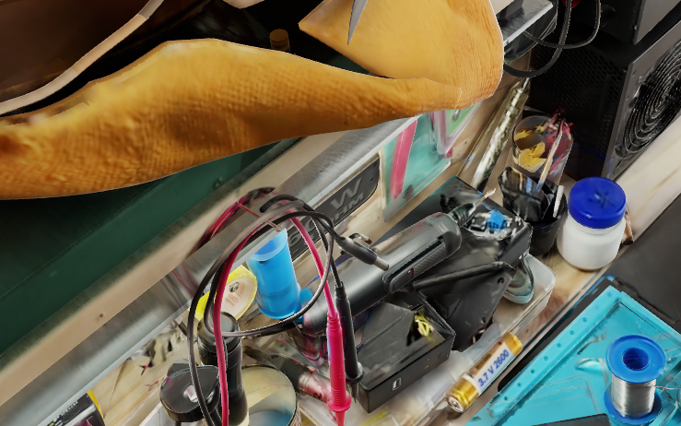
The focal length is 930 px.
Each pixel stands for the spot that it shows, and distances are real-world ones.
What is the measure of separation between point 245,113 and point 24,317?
0.384 ft

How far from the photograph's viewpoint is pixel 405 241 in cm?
64.8

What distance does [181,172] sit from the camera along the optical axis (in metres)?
0.385

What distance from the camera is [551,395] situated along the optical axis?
0.678 metres

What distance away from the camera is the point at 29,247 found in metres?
0.362

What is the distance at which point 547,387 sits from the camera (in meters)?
0.682

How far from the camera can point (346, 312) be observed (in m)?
0.535

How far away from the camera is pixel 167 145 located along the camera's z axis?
347 mm

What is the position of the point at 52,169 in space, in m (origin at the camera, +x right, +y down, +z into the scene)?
(-0.104, -0.016, 0.337)

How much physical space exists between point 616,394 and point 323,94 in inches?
15.42

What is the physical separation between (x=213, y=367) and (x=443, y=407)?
0.690ft

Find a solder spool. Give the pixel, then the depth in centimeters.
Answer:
(637, 378), 61.9 centimeters

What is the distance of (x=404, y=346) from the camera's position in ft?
2.121

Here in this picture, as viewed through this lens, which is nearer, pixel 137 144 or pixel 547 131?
pixel 137 144

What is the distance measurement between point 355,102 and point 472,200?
0.357 meters

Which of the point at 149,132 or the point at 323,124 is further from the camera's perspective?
the point at 323,124

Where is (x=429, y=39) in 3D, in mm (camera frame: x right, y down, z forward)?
(40, -78, 415)

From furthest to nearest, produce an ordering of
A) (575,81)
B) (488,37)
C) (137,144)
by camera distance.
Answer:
(575,81)
(488,37)
(137,144)
